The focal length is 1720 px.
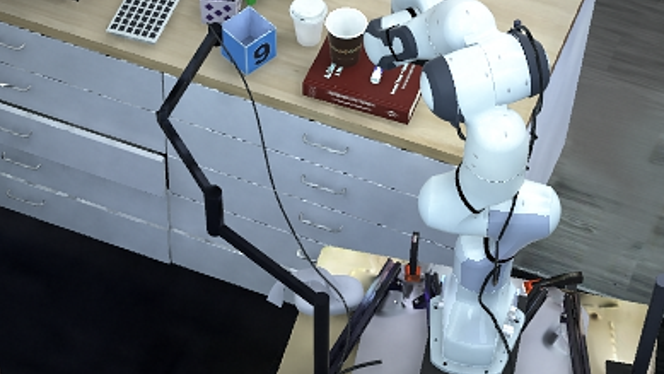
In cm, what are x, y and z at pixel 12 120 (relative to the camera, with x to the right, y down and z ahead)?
(-77.0, -16.0, 415.8)

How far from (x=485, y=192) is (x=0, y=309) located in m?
1.879

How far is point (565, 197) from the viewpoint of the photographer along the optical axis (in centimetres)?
467.6

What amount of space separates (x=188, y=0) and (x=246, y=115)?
0.310 meters

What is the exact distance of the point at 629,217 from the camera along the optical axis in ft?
15.205

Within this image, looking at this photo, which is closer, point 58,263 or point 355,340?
point 355,340

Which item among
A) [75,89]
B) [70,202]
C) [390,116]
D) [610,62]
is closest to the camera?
[390,116]

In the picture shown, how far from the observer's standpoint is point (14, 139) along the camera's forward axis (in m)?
4.218

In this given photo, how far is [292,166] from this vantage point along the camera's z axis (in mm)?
3893

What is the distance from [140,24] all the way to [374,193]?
0.642 metres

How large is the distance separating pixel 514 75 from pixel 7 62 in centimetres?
159.8

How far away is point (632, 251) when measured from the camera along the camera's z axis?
4.564 m

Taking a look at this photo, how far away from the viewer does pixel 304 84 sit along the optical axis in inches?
145.95

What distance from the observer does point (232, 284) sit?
14.736ft

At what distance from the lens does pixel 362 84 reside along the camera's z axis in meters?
3.703

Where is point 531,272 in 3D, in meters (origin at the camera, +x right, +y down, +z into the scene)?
(0.525, 0.224, 4.519)

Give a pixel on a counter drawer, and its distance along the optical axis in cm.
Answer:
[142, 233], 433.2 cm
